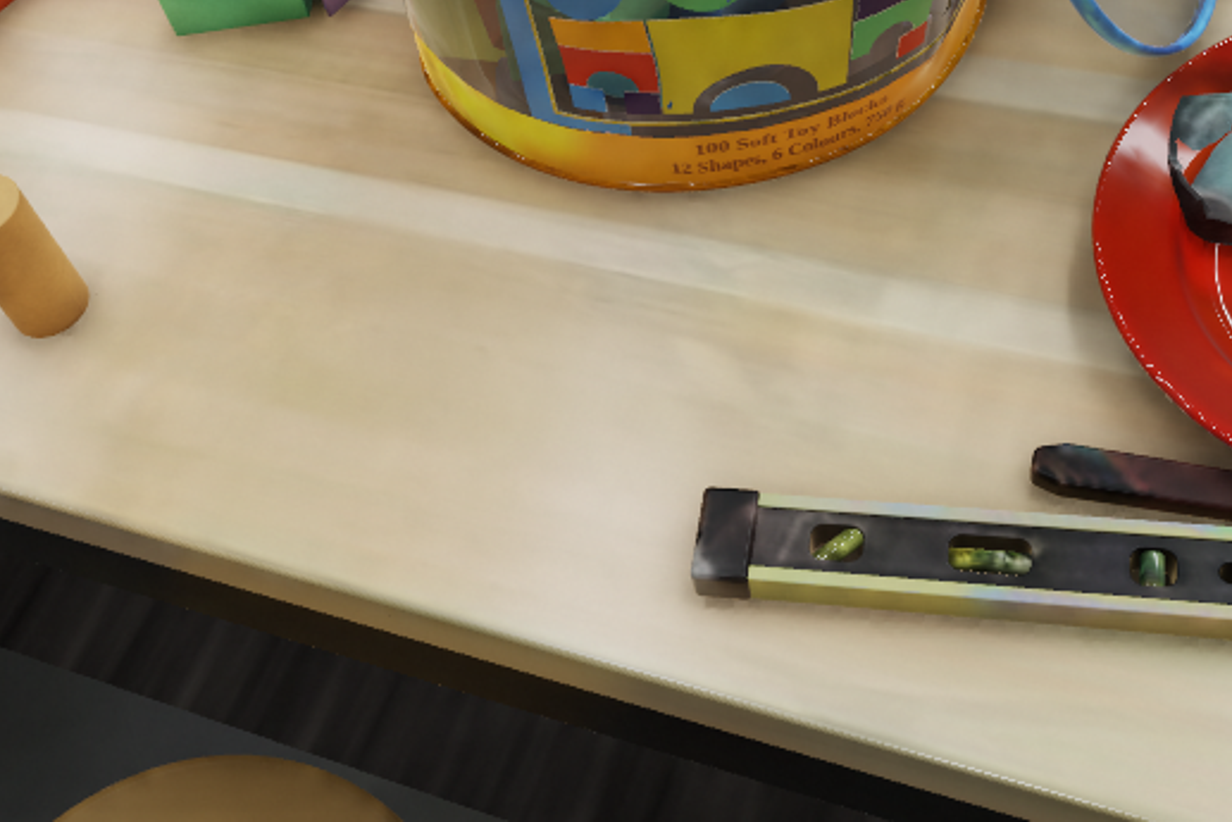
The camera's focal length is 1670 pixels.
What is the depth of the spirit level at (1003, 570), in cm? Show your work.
Real size ≈ 4.1 cm
Edges: (1000, 619), (1008, 510)
Size in the image = sqrt((1008 - 1000)^2 + (619 - 510)^2) = 109 px
Depth = focal length * real size / size in the image = 1670 * 4.1 / 109 = 62.8 cm
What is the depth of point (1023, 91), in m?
0.760
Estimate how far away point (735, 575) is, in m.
0.631
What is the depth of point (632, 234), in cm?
75.4
